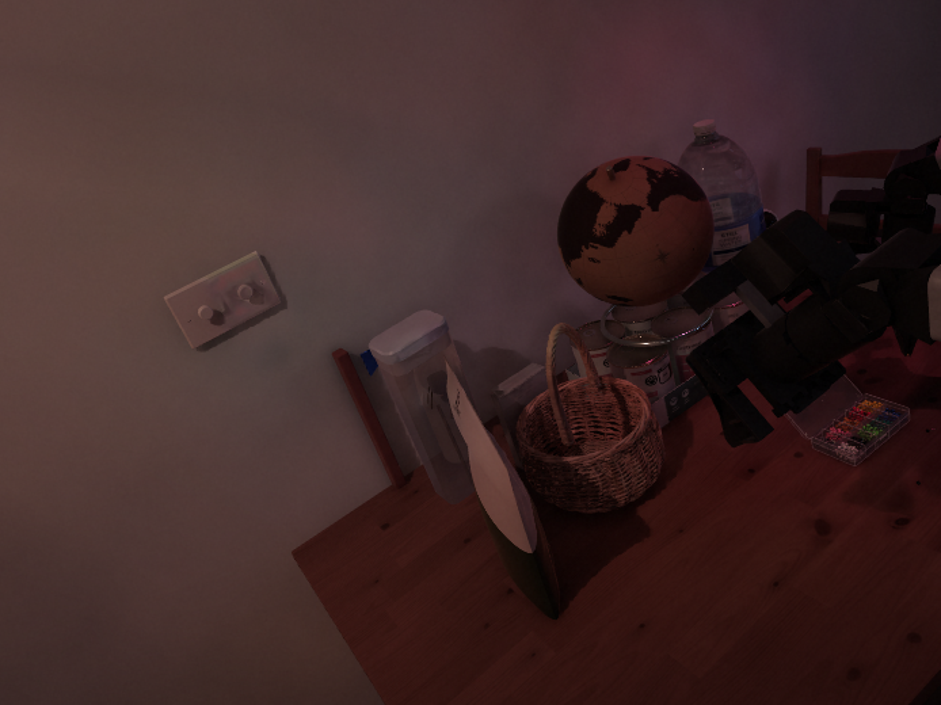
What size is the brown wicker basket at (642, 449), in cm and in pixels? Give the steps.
Physical size ≈ 22.3 cm
Edges: (538, 395), (645, 491)
Size in the image = √((645 - 538)² + (491 - 395)²) = 144 px
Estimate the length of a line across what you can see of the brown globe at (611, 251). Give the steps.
Physical size ≈ 22.8 cm
Edges: (558, 251), (710, 251)
Size in the image = 710 - 558 = 152 px
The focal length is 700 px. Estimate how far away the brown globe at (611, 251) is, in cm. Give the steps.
Depth = focal length · physical size / size in the image = 700 · 22.8 / 152 = 105.0 cm
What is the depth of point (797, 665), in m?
0.747
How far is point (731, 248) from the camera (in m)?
1.329
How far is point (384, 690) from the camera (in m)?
0.891
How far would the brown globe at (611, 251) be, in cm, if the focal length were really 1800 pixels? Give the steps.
Depth = focal length · physical size / size in the image = 1800 · 22.8 / 152 = 270.0 cm
